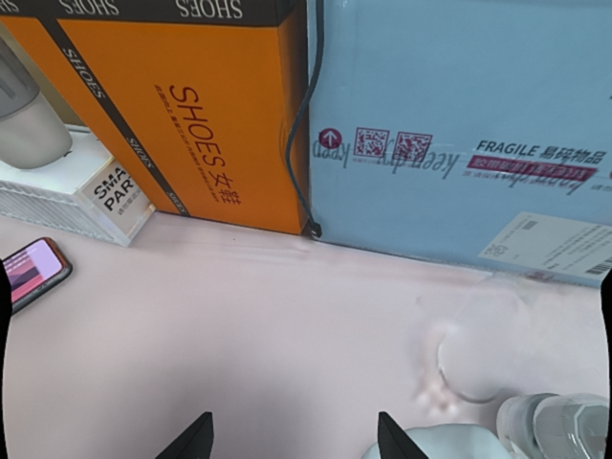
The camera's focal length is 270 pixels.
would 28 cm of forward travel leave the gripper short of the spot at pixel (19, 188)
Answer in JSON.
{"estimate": false}
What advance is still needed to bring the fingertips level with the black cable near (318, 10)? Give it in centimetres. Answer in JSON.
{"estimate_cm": 5.4}
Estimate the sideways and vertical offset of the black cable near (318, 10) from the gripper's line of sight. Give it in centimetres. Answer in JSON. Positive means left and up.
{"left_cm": -1.1, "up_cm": 17.9}
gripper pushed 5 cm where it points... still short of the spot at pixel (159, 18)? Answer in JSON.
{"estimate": true}
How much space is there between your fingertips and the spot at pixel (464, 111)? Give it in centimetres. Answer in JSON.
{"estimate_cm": 19.5}
